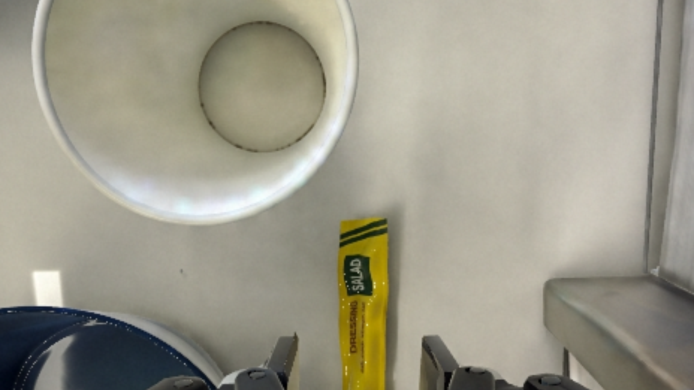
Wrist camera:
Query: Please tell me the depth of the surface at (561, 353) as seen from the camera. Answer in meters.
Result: about 0.272 m
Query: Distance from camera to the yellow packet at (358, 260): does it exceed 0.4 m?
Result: no
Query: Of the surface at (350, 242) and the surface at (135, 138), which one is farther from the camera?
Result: the surface at (350, 242)
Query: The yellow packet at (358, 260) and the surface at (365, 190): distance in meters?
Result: about 0.035 m
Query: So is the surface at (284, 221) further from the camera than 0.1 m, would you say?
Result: yes
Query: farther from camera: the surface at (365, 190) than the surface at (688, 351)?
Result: yes
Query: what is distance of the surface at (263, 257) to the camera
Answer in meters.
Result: about 0.269 m
